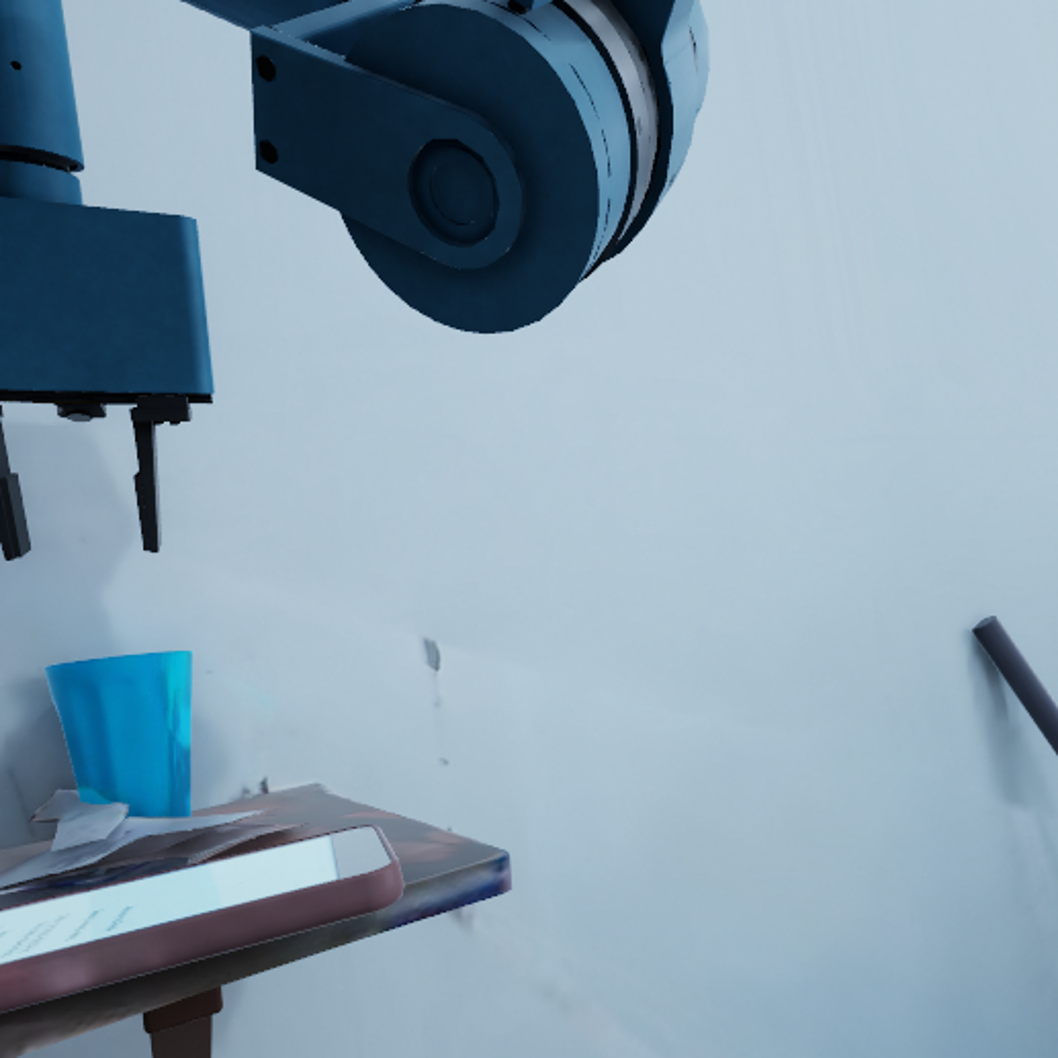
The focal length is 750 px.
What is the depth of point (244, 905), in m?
0.199
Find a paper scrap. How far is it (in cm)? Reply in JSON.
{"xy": [74, 815], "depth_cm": 38.6}
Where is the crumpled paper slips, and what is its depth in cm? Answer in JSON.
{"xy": [129, 831], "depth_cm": 37.0}
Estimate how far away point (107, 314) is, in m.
0.360
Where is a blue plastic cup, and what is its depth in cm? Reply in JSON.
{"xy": [103, 721], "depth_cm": 39.1}
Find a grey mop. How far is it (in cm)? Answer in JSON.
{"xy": [1007, 649], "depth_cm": 86.6}
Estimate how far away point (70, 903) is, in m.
0.236
